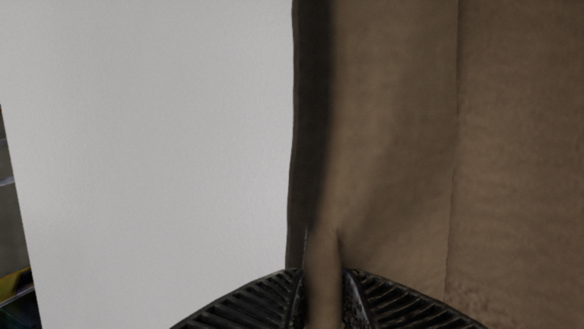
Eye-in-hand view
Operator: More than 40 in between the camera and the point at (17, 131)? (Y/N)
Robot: N.
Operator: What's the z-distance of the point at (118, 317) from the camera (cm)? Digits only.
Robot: 44.0
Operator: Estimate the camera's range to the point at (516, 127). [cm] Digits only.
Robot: 21.5
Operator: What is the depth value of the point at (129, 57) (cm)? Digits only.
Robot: 35.2
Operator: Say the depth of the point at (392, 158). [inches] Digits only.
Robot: 6.8
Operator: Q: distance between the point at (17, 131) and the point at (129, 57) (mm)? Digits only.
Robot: 150
